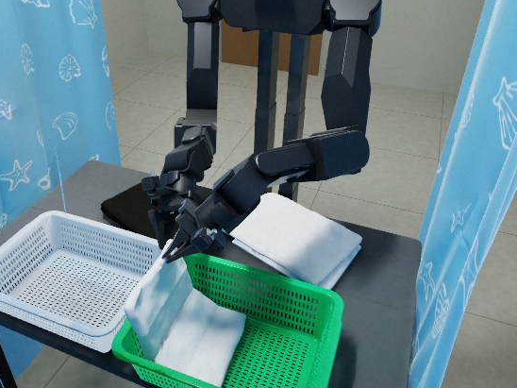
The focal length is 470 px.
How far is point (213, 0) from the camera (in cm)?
119.3
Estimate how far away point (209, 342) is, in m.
0.888
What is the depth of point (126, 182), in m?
1.389
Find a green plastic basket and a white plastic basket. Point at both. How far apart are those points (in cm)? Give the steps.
Green plastic basket: pixel (309, 376), depth ≈ 84.4 cm
White plastic basket: pixel (100, 344), depth ≈ 86.1 cm
Difference across the image ≈ 38.5 cm
Depth difference = 86.1 - 84.4 = 1.7 cm
Straight-line distance = √(difference across the image² + depth difference²) = √(38.5² + 1.7²) = 38.5 cm
